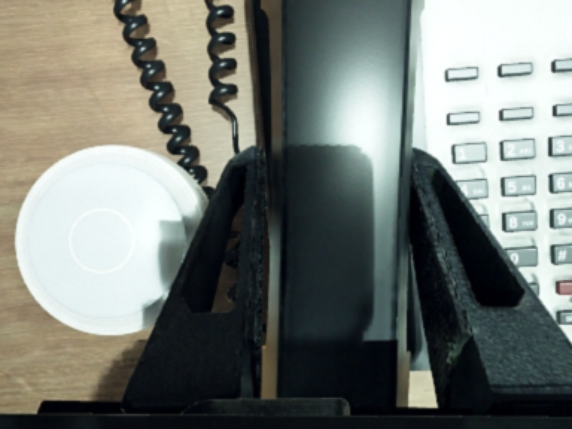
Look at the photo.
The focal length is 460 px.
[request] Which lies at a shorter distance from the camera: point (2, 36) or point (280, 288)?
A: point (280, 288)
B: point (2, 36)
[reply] A
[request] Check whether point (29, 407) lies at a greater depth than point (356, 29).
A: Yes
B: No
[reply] A
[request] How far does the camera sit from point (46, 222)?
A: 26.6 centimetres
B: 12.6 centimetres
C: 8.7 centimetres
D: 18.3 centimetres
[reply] D
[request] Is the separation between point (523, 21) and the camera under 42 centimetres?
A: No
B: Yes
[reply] B
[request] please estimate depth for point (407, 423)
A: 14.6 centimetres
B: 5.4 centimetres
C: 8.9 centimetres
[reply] B
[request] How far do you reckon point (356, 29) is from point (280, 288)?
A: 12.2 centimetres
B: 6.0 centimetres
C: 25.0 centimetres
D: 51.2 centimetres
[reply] B
